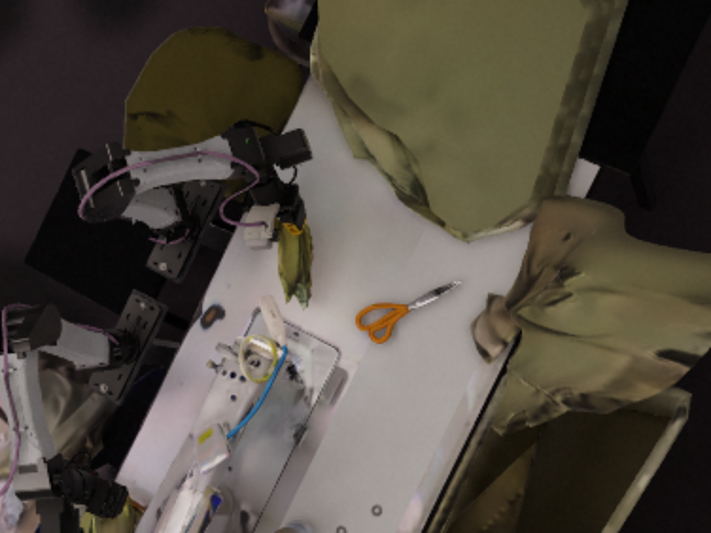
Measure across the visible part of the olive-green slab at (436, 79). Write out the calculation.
Real span ~ 40.8 cm
Opposite edges: (338, 79), (566, 79)
Apparent span = 566 - 338 = 228 px
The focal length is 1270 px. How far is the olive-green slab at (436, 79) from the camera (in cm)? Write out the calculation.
Depth = focal length * real span / apparent span = 1270 * 40.8 / 228 = 227.3 cm
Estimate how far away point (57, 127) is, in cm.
343.5
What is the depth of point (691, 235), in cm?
282.1
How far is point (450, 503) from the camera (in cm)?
220.5
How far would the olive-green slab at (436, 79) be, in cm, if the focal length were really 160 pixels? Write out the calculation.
Depth = focal length * real span / apparent span = 160 * 40.8 / 228 = 28.6 cm
